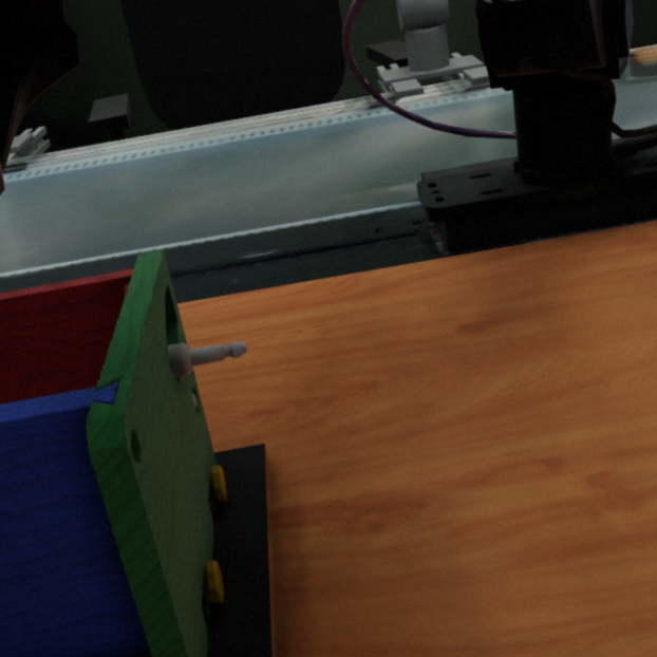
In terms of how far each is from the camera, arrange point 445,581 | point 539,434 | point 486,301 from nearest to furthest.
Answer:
point 445,581, point 539,434, point 486,301

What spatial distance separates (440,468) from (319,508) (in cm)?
5.4

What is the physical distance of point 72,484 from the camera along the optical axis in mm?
266

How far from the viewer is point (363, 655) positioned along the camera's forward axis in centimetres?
30.9

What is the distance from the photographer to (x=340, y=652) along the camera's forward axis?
12.29 inches

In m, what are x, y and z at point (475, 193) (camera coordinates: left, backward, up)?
(-0.099, -0.641, 0.090)

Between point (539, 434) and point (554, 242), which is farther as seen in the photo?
point (554, 242)

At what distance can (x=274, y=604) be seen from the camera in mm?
336

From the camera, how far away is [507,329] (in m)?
0.512

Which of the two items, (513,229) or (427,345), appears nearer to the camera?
(427,345)

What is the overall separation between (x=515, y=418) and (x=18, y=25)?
11.65 inches

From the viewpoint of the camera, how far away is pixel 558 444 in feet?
1.322

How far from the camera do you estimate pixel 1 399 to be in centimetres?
37.2

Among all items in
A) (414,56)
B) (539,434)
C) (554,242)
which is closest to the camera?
(539,434)

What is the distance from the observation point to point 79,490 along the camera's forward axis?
267mm

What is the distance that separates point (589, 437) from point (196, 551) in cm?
17.7

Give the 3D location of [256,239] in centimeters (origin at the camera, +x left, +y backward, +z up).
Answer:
(5.5, -72.6, 6.8)

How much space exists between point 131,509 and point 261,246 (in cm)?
46.8

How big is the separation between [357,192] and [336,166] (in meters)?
0.100

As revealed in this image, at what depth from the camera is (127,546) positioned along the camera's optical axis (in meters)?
0.257

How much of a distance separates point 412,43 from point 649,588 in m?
1.024

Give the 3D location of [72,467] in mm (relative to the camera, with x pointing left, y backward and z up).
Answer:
(71, -264, -38)

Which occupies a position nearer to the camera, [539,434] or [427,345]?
[539,434]
